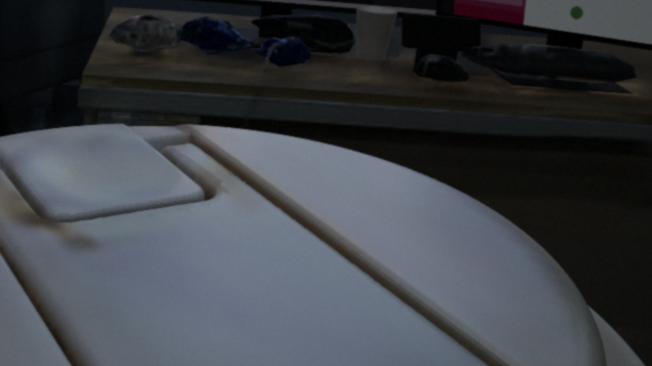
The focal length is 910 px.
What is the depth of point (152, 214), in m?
0.067
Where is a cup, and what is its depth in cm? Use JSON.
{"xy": [378, 21], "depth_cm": 165.6}
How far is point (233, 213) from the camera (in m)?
0.068
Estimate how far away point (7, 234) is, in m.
0.064
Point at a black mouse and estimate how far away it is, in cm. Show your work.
Pixel: (440, 66)
Opposite edges: (418, 64), (466, 72)
Apparent size = sqrt((466 - 418)**2 + (72 - 64)**2) = 49 px
True size ~ 8.0 cm
Depth = focal length * true size / apparent size = 910 * 8.0 / 49 = 148.6 cm
